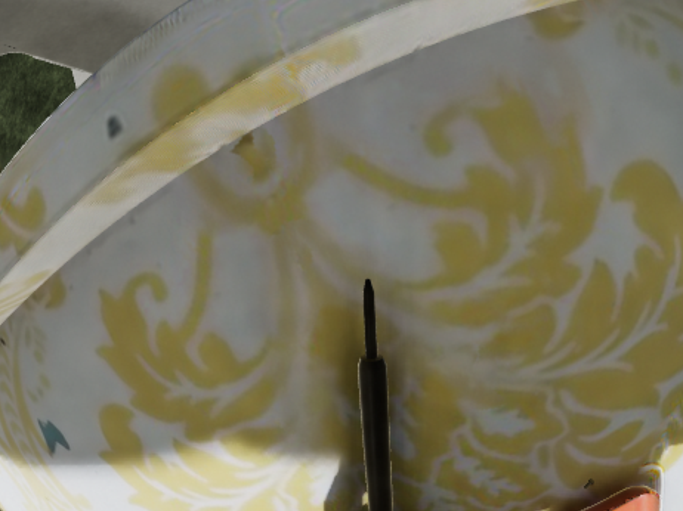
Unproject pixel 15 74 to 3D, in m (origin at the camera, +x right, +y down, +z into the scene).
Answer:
(-0.928, -0.510, 0.747)

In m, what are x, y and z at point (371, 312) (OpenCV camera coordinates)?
(0.006, 0.011, 0.071)

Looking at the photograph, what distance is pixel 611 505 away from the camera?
7.2cm

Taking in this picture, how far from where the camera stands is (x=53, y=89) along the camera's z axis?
737mm

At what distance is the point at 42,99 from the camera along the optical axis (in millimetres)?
746

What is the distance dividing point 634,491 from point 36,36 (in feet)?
1.28

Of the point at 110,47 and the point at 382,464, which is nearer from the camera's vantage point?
the point at 382,464

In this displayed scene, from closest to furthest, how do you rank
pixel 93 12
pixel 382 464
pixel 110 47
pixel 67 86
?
pixel 382 464 < pixel 93 12 < pixel 110 47 < pixel 67 86

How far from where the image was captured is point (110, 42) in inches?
9.88

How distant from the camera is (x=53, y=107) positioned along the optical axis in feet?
2.44

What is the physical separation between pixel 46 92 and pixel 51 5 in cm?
84.0

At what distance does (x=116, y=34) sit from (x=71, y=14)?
0.180 feet

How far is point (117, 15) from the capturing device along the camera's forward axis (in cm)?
22.6

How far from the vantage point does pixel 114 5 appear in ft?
0.70

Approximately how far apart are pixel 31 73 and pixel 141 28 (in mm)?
879

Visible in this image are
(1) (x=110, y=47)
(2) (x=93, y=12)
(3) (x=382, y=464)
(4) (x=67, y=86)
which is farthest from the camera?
(4) (x=67, y=86)

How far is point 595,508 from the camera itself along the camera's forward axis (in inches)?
2.94

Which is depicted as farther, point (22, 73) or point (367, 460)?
point (22, 73)

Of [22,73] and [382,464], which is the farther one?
[22,73]

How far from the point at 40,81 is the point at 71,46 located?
82.7 centimetres

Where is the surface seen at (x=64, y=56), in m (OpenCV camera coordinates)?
(-0.225, -0.159, 0.230)

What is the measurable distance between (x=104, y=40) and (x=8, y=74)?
98.8 cm

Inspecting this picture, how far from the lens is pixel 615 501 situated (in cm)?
7.2
